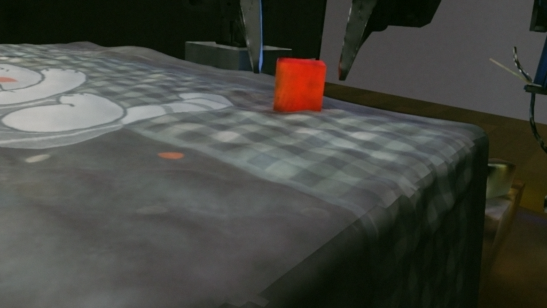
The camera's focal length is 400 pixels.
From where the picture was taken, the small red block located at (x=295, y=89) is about 244 mm away.
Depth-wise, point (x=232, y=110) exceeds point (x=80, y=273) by 146 mm.
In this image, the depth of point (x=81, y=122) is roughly 195 mm.
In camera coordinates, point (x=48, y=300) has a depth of 73 mm.
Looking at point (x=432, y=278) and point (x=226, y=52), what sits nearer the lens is point (x=432, y=278).
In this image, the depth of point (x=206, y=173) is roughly 141 mm.
